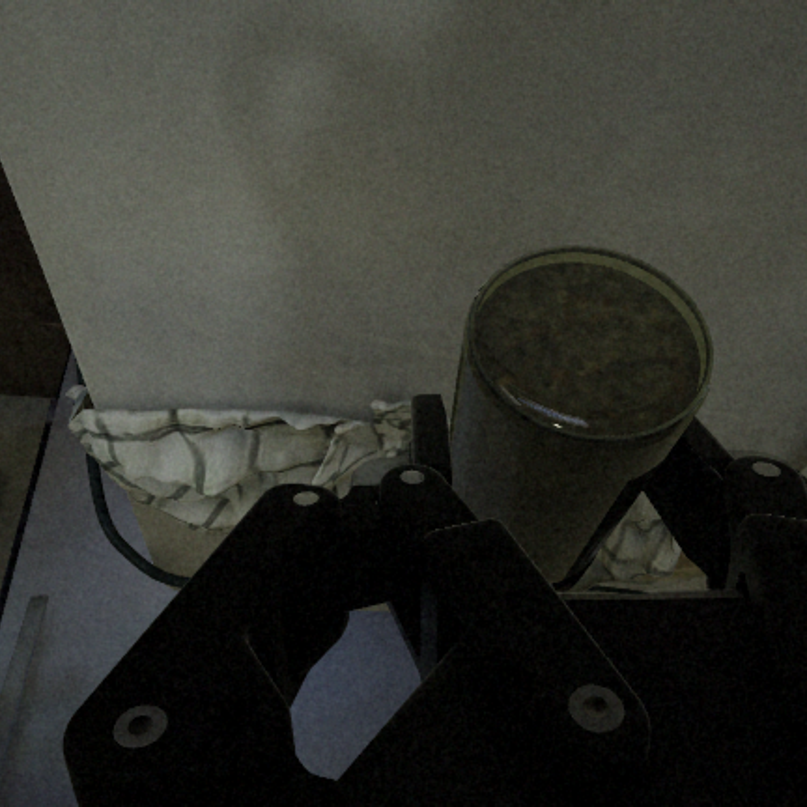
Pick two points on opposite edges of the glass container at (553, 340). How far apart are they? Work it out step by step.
Physical size ~ 4.2 cm
Edges: (464, 325), (659, 465)
Size in pixels = sqrt((659 - 464)**2 + (465 - 325)**2) = 240 px
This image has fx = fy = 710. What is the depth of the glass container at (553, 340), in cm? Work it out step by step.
Distance = focal length * physical size / size in pixels = 710 * 4.2 / 240 = 12.4 cm
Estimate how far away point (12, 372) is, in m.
1.701
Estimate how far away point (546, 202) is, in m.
0.220
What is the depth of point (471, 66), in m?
0.181
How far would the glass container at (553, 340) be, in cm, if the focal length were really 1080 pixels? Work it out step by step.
Distance = focal length * physical size / size in pixels = 1080 * 4.2 / 240 = 18.9 cm
